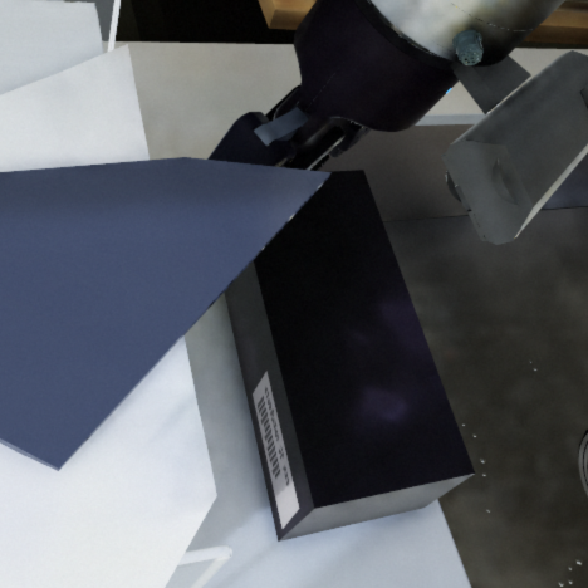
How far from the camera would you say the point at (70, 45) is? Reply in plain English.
Looking through the camera, the point at (70, 45) is about 11.8 in away.

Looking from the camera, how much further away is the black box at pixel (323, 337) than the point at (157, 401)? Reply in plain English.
The distance from the camera to the black box at pixel (323, 337) minus the distance to the point at (157, 401) comes out to 6.6 in.

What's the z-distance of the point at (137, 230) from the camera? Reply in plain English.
The estimated depth of the point at (137, 230) from the camera is 10.2 in.

